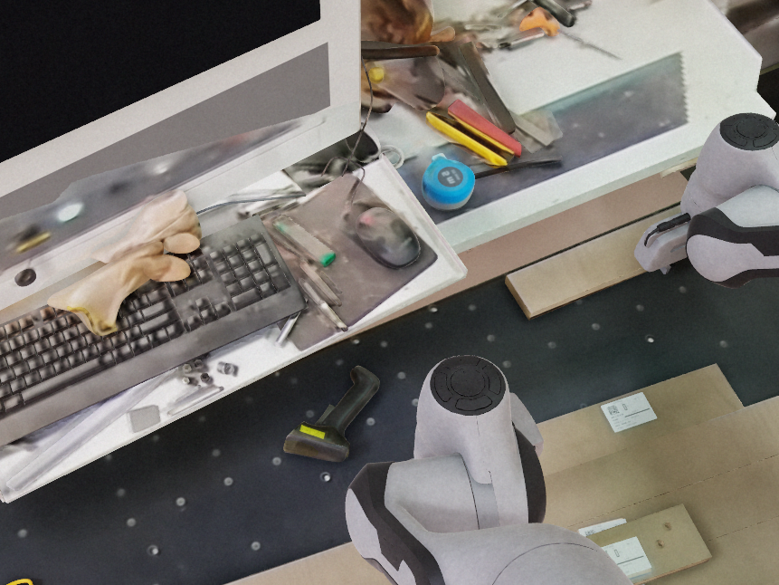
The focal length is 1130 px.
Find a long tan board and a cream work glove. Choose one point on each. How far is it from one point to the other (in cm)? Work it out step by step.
Long tan board: pixel (659, 475), depth ≈ 146.2 cm
Cream work glove: pixel (135, 260), depth ≈ 141.4 cm
Gap in the image plane ≈ 72.7 cm
Depth gap = 146.2 − 141.4 = 4.8 cm
Total distance = √(gap in the image plane² + depth gap²) = √(72.7² + 4.8²) = 72.9 cm
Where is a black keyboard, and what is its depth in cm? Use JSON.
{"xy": [239, 297], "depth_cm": 140.9}
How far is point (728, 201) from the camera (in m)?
1.394
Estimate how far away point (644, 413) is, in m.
1.511
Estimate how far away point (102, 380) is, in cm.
138.2
